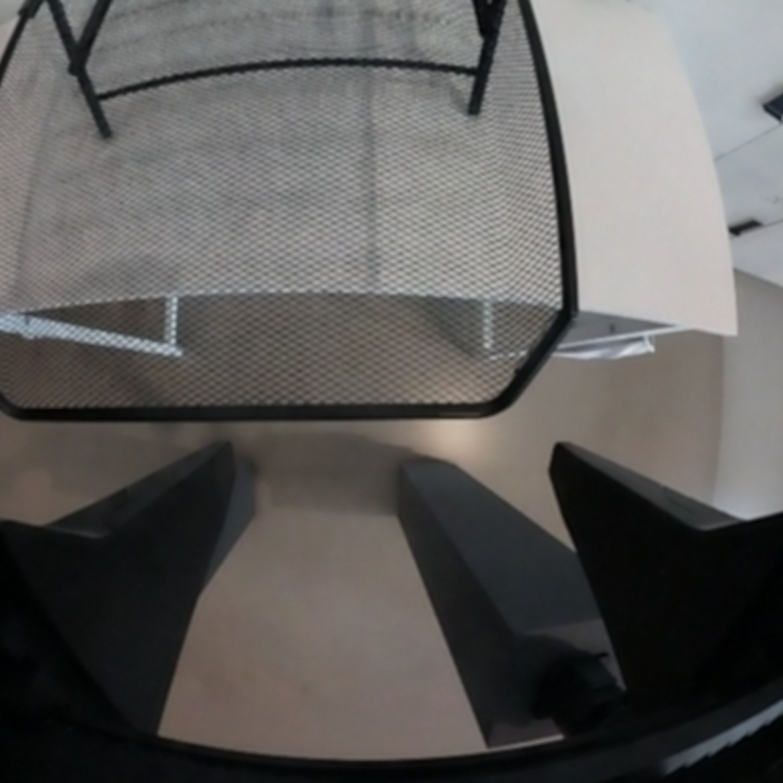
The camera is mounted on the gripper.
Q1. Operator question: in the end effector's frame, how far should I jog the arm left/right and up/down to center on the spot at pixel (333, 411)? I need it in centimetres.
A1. Go 2.1 cm to the left and 1.1 cm down.

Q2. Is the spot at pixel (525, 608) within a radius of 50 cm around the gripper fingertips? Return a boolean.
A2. True

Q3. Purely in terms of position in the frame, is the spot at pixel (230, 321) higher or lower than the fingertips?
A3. The spot at pixel (230, 321) is higher in the frame.

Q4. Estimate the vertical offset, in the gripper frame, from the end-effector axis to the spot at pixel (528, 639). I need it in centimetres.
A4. Approximately 22.6 cm down.

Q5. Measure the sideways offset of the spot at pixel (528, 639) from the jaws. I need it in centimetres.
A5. Should be 12.4 cm to the right.

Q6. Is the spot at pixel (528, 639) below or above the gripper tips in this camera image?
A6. The spot at pixel (528, 639) appears below the gripper tips in the camera image.

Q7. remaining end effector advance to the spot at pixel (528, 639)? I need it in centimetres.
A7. 9.5 cm forward.

